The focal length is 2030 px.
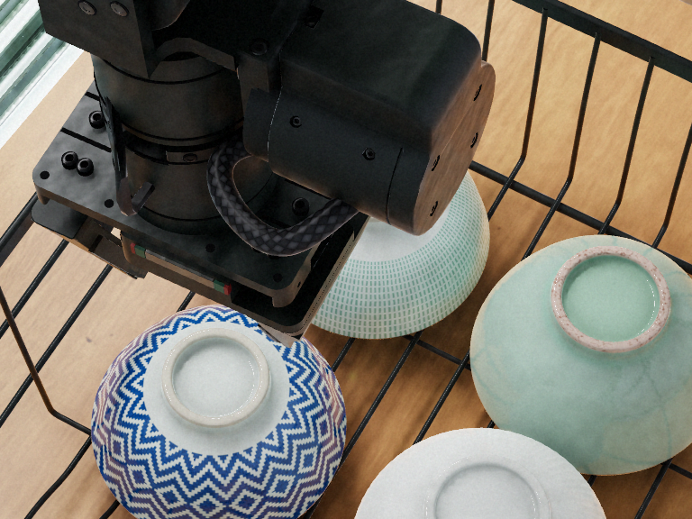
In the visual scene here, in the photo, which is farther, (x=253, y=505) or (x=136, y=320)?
(x=136, y=320)

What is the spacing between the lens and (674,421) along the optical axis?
90.9cm

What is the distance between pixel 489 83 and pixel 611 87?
45.0cm

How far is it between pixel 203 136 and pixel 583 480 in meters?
0.315

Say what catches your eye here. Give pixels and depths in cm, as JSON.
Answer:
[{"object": "celadon green bowl", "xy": [628, 385], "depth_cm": 89.3}, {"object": "black wire dish rack", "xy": [683, 68], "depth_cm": 87.7}]

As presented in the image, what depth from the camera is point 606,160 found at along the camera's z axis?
3.395 feet

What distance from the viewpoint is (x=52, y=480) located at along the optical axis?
0.952 metres

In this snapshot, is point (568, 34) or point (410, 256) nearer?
point (410, 256)

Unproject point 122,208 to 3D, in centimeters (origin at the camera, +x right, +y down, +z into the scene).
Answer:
(-7.2, -1.6, 65.6)

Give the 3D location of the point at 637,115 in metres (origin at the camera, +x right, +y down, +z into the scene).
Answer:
(0.133, -0.065, 0.921)

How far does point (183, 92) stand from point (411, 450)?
0.312m

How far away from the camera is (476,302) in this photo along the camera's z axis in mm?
997

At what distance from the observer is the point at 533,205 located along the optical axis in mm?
1022

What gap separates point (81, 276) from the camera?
1.004 m

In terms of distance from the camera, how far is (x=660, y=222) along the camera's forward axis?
101.8 centimetres

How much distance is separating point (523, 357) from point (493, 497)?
81 mm

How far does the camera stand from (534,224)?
1.017 meters

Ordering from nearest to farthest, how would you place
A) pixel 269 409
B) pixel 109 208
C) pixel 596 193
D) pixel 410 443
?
1. pixel 109 208
2. pixel 269 409
3. pixel 410 443
4. pixel 596 193
